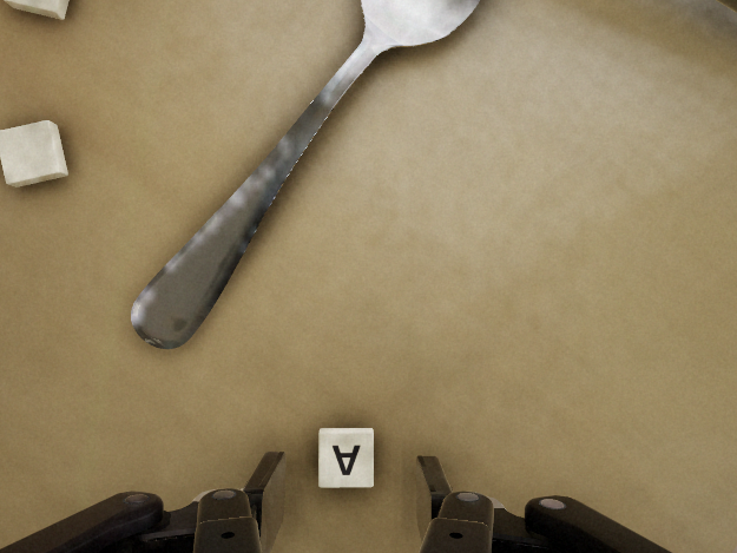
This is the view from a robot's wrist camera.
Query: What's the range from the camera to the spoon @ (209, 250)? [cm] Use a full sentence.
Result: Looking through the camera, the spoon @ (209, 250) is about 17.3 centimeters away.
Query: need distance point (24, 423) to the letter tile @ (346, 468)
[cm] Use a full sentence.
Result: The segment joining point (24, 423) and the letter tile @ (346, 468) has a length of 11.3 centimeters.
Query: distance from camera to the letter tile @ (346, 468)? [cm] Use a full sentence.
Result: From the viewpoint of this photo, the letter tile @ (346, 468) is 17.1 centimeters away.
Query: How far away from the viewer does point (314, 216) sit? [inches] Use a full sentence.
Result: The camera sees point (314, 216) at a depth of 7.0 inches.
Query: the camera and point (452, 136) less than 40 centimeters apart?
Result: Yes
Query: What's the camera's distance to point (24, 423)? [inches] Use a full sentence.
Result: The estimated depth of point (24, 423) from the camera is 6.9 inches.
